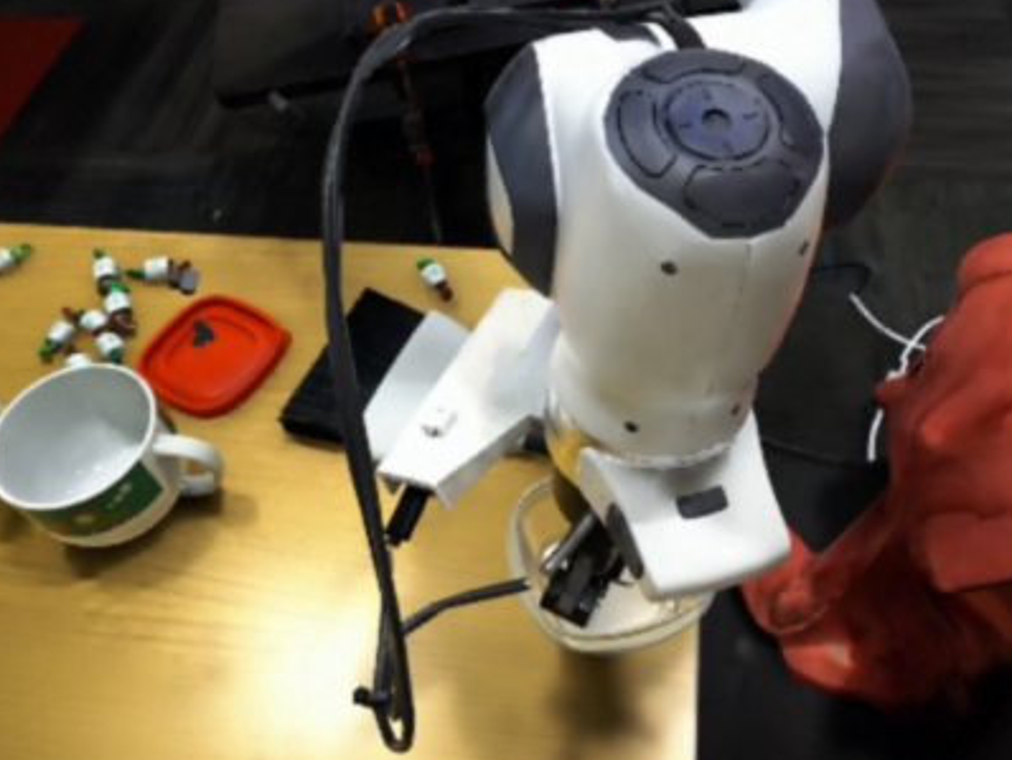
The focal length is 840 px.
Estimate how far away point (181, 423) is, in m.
0.683
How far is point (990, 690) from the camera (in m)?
0.639
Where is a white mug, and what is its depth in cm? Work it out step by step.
Location: (77, 461)
Opposite edges: (23, 391), (157, 520)
Size in the image = √((157 - 23)² + (520 - 391)²) = 186 px
True size ≈ 13.5 cm
Distance = focal length · true size / size in the image = 840 · 13.5 / 186 = 61.0 cm
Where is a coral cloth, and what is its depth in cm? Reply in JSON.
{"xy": [901, 611], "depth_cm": 71.4}
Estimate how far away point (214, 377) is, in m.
0.699
